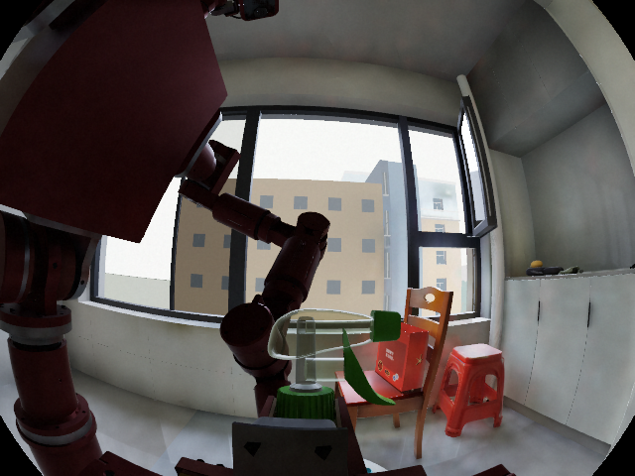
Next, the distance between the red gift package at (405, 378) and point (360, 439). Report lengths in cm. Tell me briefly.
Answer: Roughly 55.1 centimeters.
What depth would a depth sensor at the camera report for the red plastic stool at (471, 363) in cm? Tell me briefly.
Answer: Somewhere near 106.3 centimeters.
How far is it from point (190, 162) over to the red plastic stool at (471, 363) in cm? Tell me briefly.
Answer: 150.0 centimeters
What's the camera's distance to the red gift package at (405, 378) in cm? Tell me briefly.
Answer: Around 93.3 centimeters.
